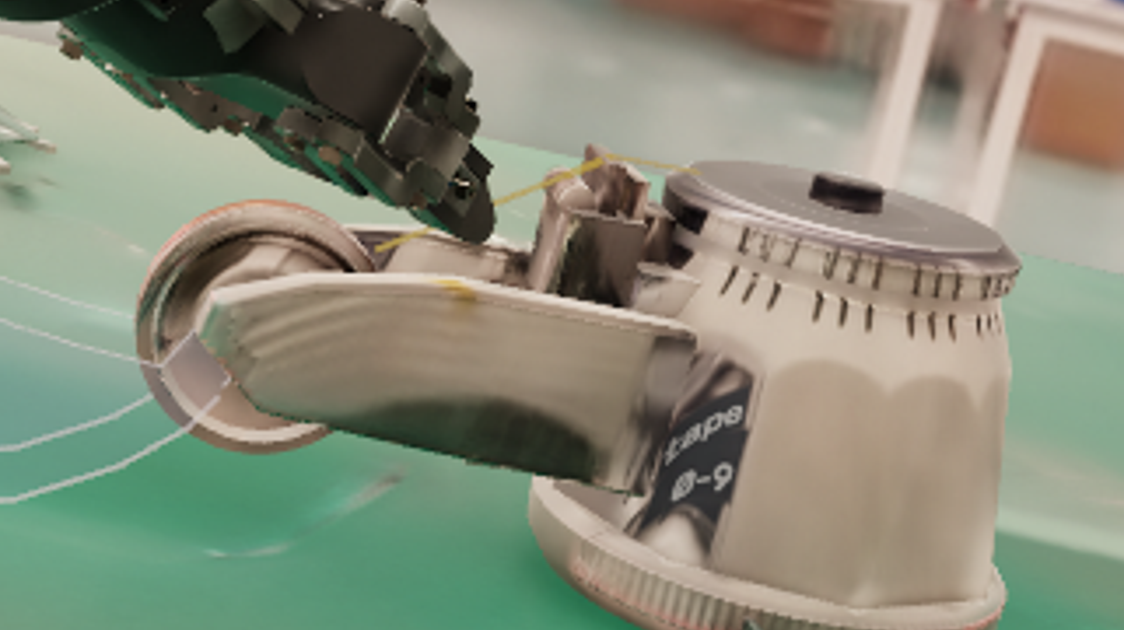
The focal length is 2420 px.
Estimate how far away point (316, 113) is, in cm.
52.7
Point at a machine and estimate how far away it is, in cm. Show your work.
Location: (835, 393)
Edge pixels: (207, 348), (1000, 447)
Apparent span = √((1000 − 207)² + (447 − 348)²) = 799 px
Actual span ≈ 26.0 cm
Depth = focal length × actual span / apparent span = 2420 × 26.0 / 799 = 78.7 cm
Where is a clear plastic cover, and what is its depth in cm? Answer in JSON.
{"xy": [47, 369], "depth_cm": 76.6}
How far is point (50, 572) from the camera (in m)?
0.737
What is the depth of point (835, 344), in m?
0.766
